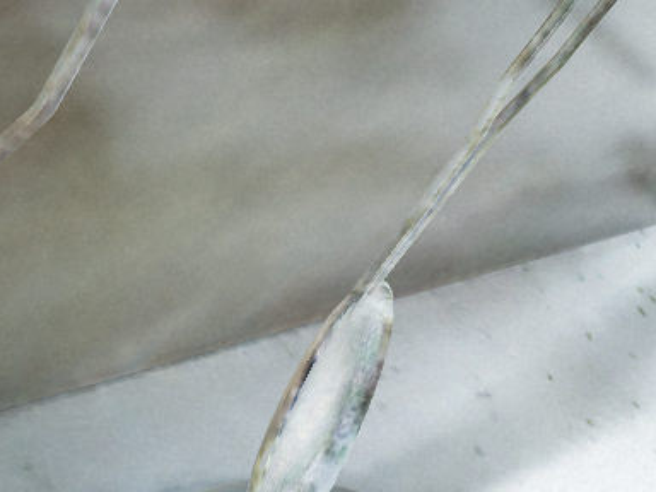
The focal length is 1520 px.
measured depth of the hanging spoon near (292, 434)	9.2 inches.
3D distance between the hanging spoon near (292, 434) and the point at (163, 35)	2.8 inches.
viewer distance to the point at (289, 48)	11.2 inches.
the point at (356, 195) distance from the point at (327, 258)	0.9 inches.
